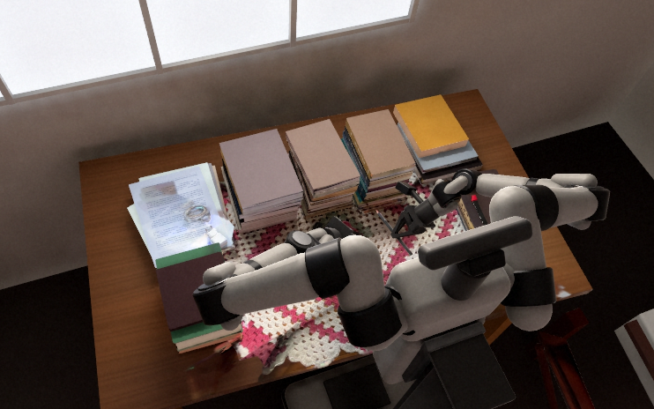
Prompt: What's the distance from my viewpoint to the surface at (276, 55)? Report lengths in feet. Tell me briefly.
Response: Seen from the camera, the surface at (276, 55) lies at a depth of 5.7 feet.

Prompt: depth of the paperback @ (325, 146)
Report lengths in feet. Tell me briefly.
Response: The distance between the lens and the paperback @ (325, 146) is 5.2 feet.

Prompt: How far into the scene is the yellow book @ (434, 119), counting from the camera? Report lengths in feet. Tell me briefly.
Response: The yellow book @ (434, 119) appears at a camera distance of 5.9 feet.

